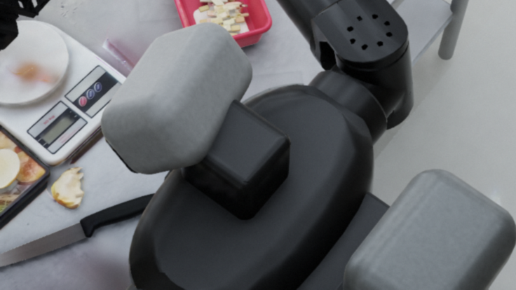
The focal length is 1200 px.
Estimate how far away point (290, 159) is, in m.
1.270
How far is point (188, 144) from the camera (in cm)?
115.4
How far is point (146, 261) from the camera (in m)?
1.204
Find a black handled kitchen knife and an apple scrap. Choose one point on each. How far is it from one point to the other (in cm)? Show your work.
Black handled kitchen knife: pixel (104, 216), depth: about 175.2 cm
Apple scrap: pixel (70, 195), depth: about 178.0 cm
Offset in the image plane: about 6.3 cm
Depth offset = 178.0 - 175.2 = 2.8 cm
Straight-line distance = sqrt(offset in the image plane^2 + depth offset^2) = sqrt(6.3^2 + 2.8^2) = 6.9 cm
